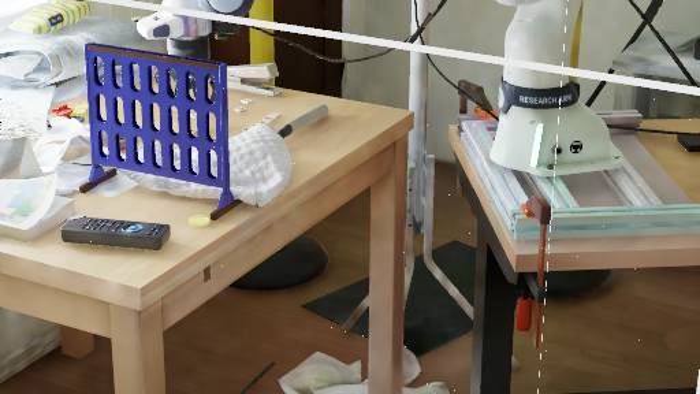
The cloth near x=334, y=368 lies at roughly 3.1 meters from the camera.
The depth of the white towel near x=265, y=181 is 2.3 meters.
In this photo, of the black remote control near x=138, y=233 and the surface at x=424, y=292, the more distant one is the surface at x=424, y=292.
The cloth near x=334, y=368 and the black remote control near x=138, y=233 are 1.2 meters apart.
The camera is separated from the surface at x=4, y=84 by 2.8 meters.
